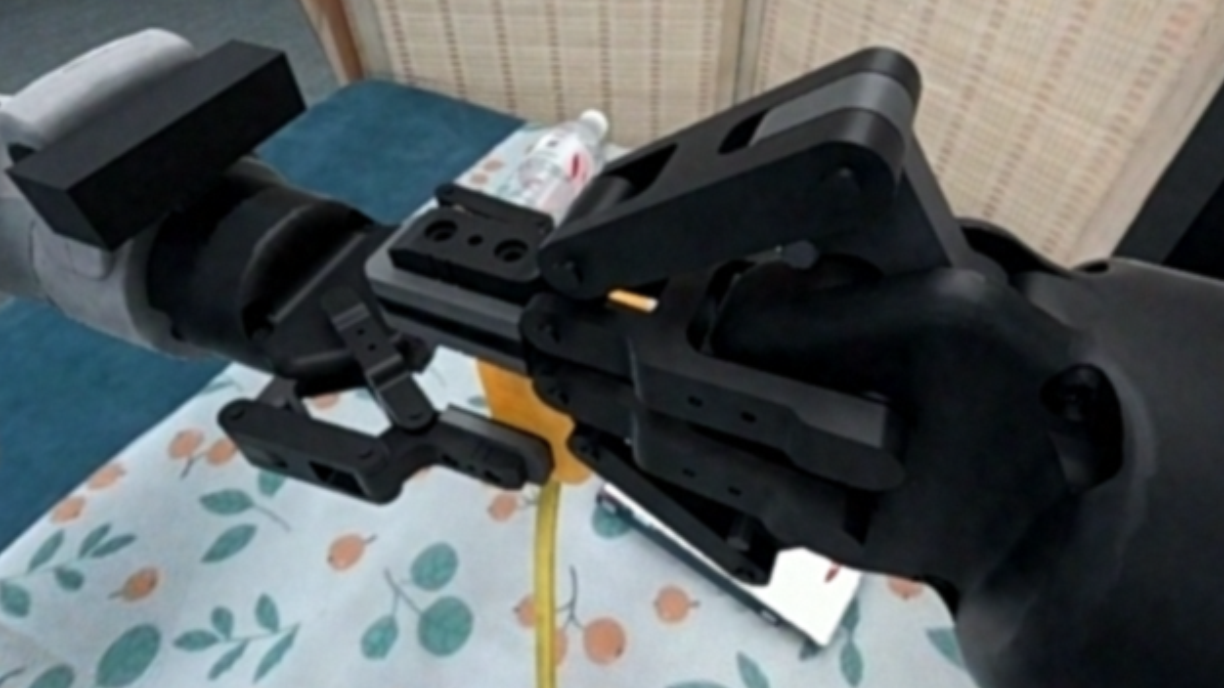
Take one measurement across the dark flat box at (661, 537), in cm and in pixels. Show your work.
Actual size ≈ 14.5 cm
Edge pixels: (598, 490), (778, 625)
Size in the image = √((778 − 598)² + (625 − 490)²) = 225 px
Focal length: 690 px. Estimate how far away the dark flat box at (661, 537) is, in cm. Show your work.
Depth = focal length × actual size ÷ size in the image = 690 × 14.5 ÷ 225 = 44.5 cm
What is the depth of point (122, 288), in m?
0.251
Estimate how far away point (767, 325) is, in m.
0.106
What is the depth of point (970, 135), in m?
0.684
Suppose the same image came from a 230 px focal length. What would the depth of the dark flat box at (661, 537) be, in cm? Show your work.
Depth = focal length × actual size ÷ size in the image = 230 × 14.5 ÷ 225 = 14.8 cm
